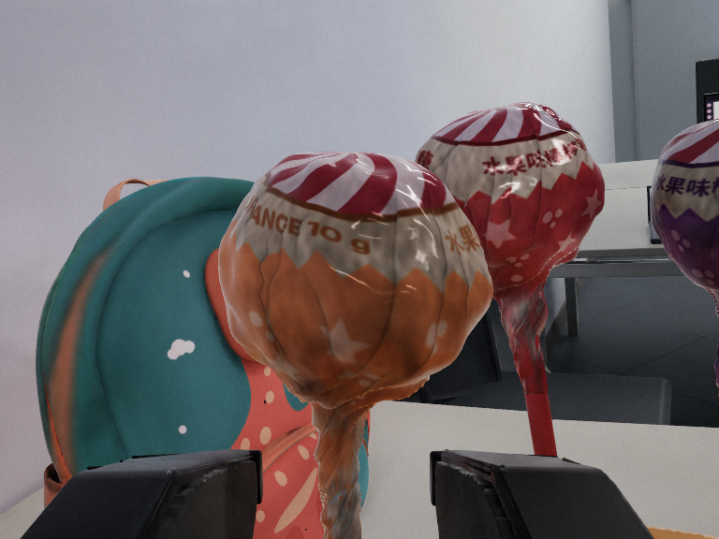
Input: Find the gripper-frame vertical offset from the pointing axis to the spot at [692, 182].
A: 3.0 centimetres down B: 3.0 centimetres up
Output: B: 3.0 centimetres up
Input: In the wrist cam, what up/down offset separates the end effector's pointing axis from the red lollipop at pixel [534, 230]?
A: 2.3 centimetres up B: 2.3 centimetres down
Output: A: 2.3 centimetres up
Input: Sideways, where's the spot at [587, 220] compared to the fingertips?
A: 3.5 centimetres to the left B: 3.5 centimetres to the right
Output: B: 3.5 centimetres to the right
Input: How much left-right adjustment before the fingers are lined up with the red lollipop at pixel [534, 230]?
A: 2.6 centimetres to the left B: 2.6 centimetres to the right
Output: B: 2.6 centimetres to the right
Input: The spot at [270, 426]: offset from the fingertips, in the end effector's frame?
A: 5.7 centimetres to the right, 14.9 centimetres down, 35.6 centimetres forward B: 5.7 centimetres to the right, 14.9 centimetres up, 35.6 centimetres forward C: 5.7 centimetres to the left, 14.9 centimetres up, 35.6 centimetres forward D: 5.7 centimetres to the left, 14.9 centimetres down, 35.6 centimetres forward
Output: D: 5.7 centimetres to the left, 14.9 centimetres down, 35.6 centimetres forward
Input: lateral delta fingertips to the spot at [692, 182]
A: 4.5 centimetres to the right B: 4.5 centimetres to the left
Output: A: 4.5 centimetres to the right
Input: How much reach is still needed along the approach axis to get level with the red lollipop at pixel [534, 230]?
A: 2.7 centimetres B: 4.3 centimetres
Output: A: 2.7 centimetres
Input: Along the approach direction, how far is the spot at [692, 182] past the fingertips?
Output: 2.3 centimetres
